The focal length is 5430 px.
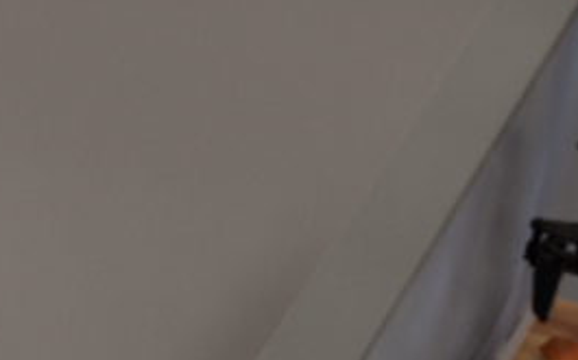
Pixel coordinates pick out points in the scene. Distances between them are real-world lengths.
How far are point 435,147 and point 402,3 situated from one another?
2.06 metres

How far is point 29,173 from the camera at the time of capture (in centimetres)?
511.7

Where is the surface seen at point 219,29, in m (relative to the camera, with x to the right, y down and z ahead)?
(-0.070, -0.152, 5.484)

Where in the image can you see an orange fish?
(572, 354)

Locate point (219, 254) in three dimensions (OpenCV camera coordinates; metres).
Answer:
(-0.065, 0.069, 5.036)

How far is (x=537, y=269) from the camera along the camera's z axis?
3.72 m

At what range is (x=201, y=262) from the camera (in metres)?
5.01

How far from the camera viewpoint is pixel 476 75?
3.68 meters

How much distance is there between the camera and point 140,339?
4858mm

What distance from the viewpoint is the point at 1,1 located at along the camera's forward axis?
17.891 feet

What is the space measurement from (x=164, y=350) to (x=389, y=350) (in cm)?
145.3

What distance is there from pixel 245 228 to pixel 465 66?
4.656 ft

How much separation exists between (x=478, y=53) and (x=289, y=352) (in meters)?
0.50

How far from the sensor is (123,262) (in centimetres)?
498.6

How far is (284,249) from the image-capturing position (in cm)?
506.8
